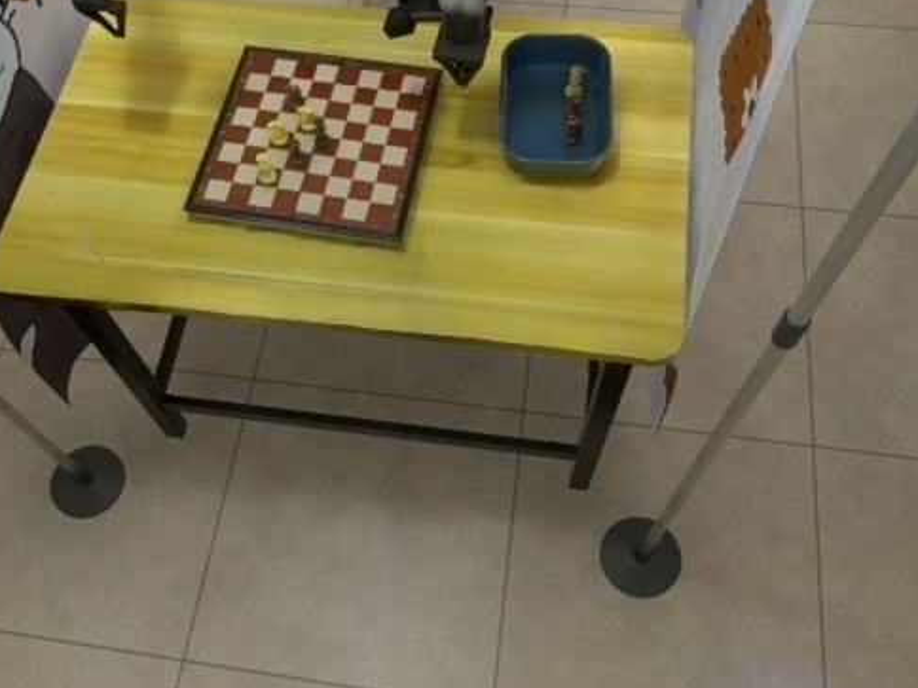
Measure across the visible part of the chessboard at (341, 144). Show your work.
True size ~ 32.8 cm
Opposite edges: (214, 126), (422, 157)
Size in the image = sqrt((422 - 214)**2 + (157 - 126)**2) = 210 px
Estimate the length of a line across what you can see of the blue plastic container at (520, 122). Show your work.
True size ~ 16.7 cm
Opposite edges: (498, 105), (612, 105)
Size in the image = 612 - 498 = 114 px
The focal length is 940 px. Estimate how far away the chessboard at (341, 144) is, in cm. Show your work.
Depth = focal length * true size / size in the image = 940 * 32.8 / 210 = 146.8 cm
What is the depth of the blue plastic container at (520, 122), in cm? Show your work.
Depth = focal length * true size / size in the image = 940 * 16.7 / 114 = 137.7 cm
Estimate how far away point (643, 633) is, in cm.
180.2
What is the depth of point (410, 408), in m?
2.048
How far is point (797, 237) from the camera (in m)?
2.193
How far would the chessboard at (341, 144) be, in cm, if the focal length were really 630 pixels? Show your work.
Depth = focal length * true size / size in the image = 630 * 32.8 / 210 = 98.4 cm
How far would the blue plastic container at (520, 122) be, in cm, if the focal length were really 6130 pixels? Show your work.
Depth = focal length * true size / size in the image = 6130 * 16.7 / 114 = 898.0 cm
